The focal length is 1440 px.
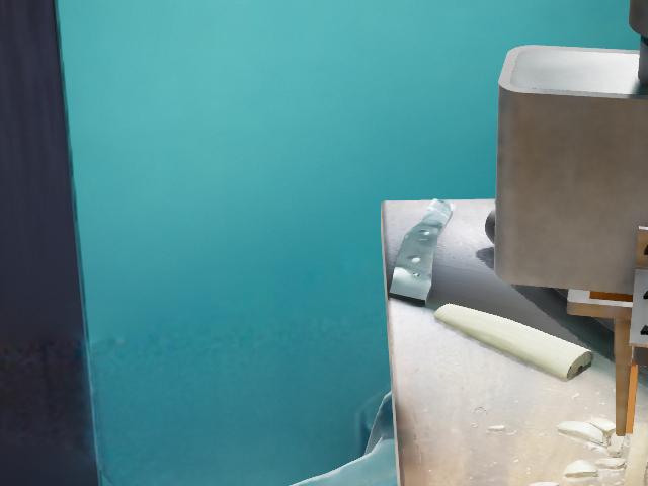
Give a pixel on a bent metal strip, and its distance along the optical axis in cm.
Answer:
[419, 273], 83.3 cm

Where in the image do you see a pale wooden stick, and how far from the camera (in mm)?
(563, 362), 738 mm

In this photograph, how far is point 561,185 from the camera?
541 millimetres

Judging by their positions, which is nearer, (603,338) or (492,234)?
(603,338)

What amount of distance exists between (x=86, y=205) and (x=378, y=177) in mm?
297

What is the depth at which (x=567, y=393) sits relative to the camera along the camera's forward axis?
0.725m

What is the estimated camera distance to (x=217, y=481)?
1.610m

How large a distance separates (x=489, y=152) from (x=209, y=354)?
0.371m

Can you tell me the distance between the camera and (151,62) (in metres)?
1.394

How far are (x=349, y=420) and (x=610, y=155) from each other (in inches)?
42.14

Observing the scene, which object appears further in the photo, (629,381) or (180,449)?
(180,449)

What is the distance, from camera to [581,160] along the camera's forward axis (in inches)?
21.01

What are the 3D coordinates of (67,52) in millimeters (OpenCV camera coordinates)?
(-248, -184, 1390)

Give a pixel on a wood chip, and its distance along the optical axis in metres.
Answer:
(571, 426), 0.693 metres

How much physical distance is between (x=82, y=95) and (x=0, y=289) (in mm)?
232

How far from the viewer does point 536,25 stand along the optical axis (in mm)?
1375

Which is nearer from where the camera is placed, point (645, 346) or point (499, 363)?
point (645, 346)

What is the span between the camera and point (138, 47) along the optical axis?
138.7 centimetres

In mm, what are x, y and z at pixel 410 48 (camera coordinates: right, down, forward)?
(83, -188, 1386)

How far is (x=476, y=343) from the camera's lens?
77.0 centimetres
